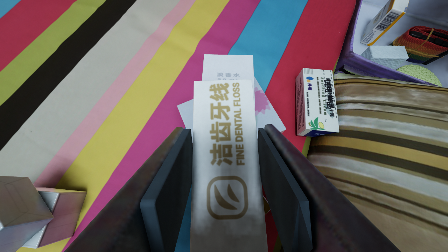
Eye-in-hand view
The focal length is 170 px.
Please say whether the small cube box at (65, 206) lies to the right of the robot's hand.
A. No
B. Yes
A. No

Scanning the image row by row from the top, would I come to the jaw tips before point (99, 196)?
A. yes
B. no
A. yes

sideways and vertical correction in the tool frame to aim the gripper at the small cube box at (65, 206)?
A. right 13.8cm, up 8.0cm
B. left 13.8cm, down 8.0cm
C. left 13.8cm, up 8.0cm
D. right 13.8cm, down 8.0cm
B. left 13.8cm, down 8.0cm

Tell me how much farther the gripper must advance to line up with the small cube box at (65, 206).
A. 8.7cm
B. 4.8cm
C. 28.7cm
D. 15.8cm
B. 4.8cm

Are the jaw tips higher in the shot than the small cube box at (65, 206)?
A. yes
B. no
A. yes

